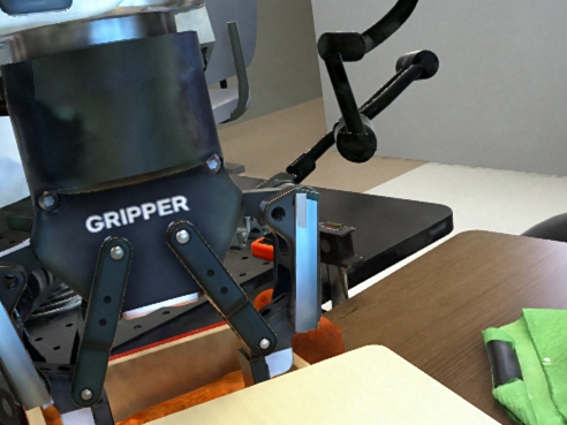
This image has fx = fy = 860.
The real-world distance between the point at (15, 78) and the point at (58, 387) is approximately 11.8 centimeters.
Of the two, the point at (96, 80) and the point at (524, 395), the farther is the point at (524, 395).
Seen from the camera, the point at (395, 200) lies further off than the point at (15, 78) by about 51.7 centimeters.
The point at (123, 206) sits 32.5 centimeters from the camera.
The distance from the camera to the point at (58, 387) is 32.9 centimeters.
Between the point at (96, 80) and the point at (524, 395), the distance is 30.0 centimeters.
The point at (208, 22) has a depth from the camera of 39.9 centimeters.
